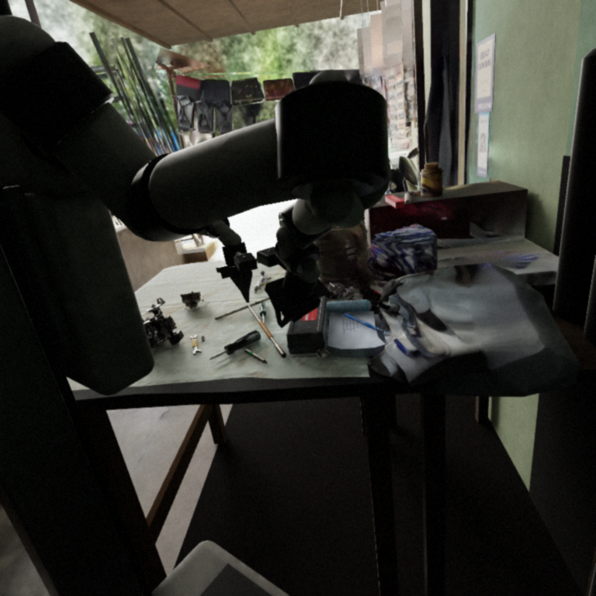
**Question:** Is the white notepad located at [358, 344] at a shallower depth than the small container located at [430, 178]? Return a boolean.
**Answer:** true

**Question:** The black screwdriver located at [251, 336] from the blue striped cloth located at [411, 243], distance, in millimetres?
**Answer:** It's about 441 mm.

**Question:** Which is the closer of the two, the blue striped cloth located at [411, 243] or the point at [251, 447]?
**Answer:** The blue striped cloth located at [411, 243] is nearer.

